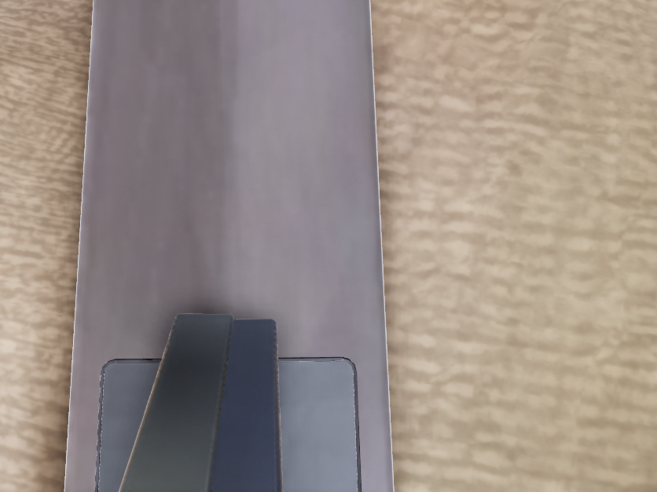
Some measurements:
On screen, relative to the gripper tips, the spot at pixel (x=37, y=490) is lower.
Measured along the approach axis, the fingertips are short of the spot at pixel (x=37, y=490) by 2 centimetres.
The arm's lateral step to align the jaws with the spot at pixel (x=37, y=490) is 3 centimetres left.
